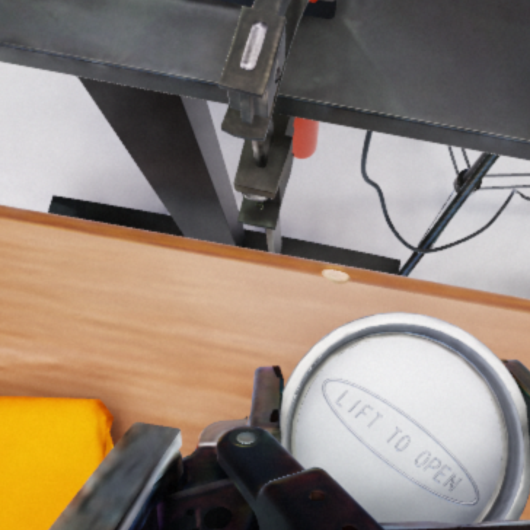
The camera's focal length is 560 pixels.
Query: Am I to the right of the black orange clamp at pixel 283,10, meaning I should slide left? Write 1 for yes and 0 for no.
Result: 1
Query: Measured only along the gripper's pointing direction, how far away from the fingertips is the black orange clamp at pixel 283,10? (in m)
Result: 0.087 m
